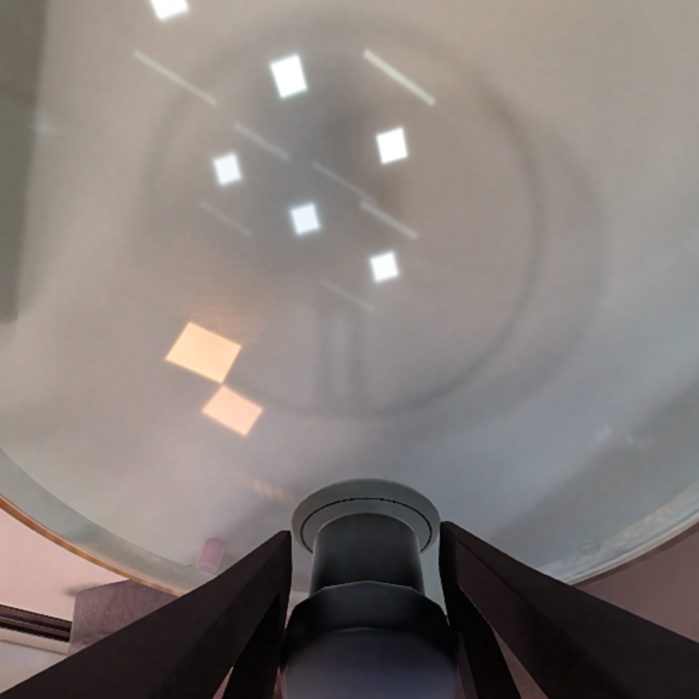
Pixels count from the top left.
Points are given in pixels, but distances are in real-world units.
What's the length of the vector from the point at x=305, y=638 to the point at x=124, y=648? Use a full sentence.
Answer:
The vector from the point at x=305, y=638 to the point at x=124, y=648 has a length of 43mm.
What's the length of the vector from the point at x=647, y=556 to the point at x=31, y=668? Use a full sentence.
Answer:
The vector from the point at x=647, y=556 to the point at x=31, y=668 has a length of 1043mm.
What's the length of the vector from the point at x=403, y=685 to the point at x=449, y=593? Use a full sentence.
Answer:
The vector from the point at x=403, y=685 to the point at x=449, y=593 has a length of 21mm.
